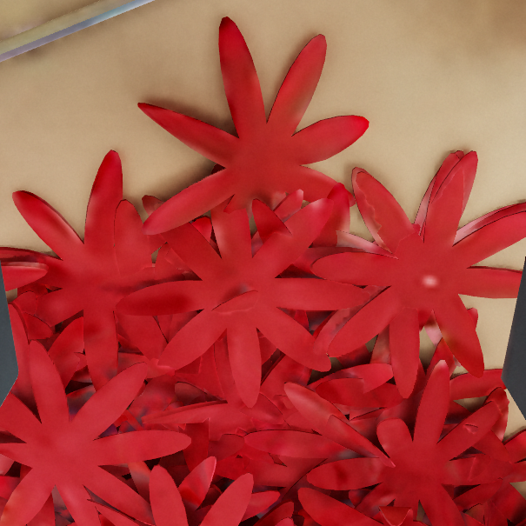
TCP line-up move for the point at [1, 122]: Left 6.1 centimeters and up 0.6 centimeters.
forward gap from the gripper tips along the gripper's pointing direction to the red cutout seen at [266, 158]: 7.7 centimeters.
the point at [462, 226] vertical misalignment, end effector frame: Down 2.1 centimeters.
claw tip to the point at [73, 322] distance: 9.9 centimeters.
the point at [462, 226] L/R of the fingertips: Right.
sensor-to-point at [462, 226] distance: 16.0 centimeters.
